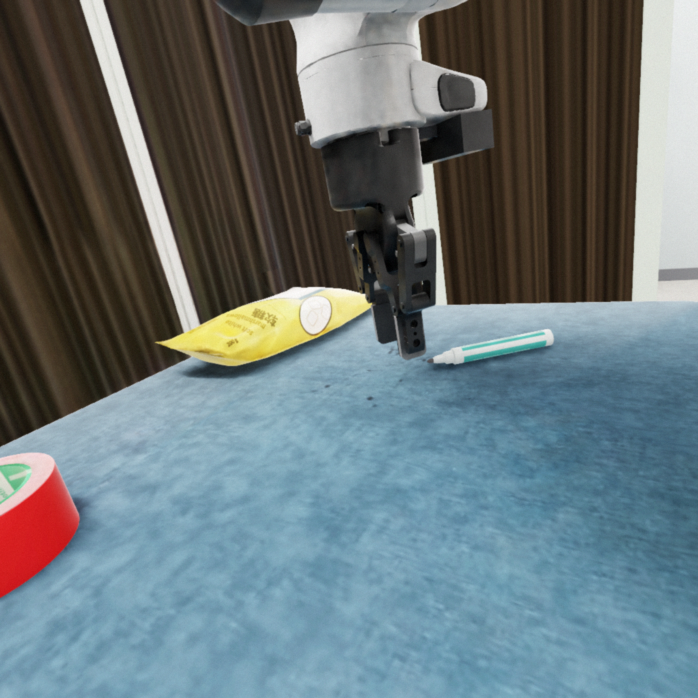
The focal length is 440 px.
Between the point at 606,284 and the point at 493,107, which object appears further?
the point at 606,284

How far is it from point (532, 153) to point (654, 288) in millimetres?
567

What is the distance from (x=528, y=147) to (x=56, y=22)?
1064 millimetres

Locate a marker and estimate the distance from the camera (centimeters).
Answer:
[501, 349], 44.9 centimeters

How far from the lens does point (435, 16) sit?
1063 millimetres

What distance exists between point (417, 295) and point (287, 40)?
0.840m

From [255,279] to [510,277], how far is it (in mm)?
768

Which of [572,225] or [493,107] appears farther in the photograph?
[572,225]

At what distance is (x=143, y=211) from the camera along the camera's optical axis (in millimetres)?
774

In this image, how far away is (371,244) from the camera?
0.335 meters

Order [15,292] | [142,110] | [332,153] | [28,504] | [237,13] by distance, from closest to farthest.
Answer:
[237,13] → [28,504] → [332,153] → [15,292] → [142,110]

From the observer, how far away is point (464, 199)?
47.47 inches

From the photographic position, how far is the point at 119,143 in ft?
2.407

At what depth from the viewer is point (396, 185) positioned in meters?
0.312

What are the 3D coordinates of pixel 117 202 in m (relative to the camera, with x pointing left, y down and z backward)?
(0.382, -0.241, -0.727)

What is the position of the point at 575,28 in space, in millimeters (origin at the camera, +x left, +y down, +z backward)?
(-574, -812, -1114)

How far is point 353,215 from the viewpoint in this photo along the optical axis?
3.515 feet

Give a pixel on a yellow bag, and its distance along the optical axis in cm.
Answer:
(227, 331), 50.8 cm

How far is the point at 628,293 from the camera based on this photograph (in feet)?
4.471
